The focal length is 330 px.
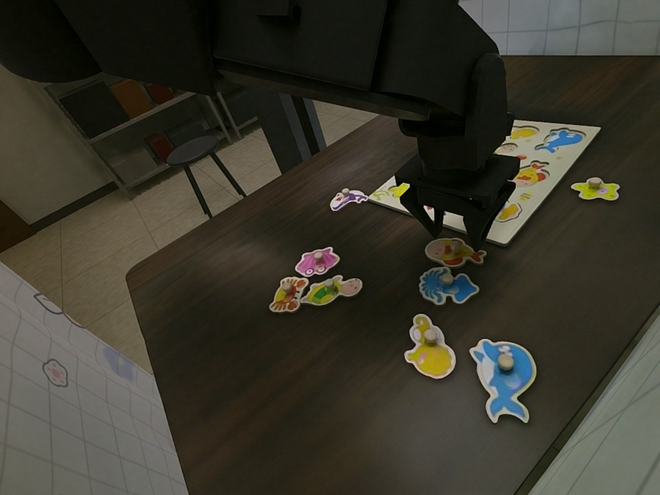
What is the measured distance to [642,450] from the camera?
0.285 ft

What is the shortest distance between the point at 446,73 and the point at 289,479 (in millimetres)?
338

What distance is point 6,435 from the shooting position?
15.76 inches

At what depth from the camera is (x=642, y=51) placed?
0.635 metres

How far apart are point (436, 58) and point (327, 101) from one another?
0.082 meters

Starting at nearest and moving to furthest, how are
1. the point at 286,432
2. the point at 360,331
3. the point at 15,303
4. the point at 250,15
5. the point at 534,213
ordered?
the point at 250,15 → the point at 286,432 → the point at 360,331 → the point at 534,213 → the point at 15,303

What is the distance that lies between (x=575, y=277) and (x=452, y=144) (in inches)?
8.01

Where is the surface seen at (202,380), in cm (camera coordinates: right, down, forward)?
(-14.6, 15.2, 37.5)

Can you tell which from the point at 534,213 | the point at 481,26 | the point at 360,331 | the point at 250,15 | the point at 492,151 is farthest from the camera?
the point at 481,26

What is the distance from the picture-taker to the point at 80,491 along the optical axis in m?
0.445

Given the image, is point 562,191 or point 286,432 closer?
point 286,432

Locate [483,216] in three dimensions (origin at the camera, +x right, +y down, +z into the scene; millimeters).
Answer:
(138, -28, 296)

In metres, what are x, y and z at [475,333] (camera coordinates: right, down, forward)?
(0.145, 0.086, 0.326)

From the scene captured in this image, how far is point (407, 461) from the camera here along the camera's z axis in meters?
0.264

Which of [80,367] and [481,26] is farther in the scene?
[481,26]

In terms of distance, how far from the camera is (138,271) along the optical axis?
1.898 ft

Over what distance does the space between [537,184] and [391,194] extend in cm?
20.0

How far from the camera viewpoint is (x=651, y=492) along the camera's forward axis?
0.066m

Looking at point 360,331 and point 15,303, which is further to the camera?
point 15,303

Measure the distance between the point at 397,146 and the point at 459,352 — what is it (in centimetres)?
44.5

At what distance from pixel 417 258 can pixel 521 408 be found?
7.80 inches

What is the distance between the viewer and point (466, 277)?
0.373m

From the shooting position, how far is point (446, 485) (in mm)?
247
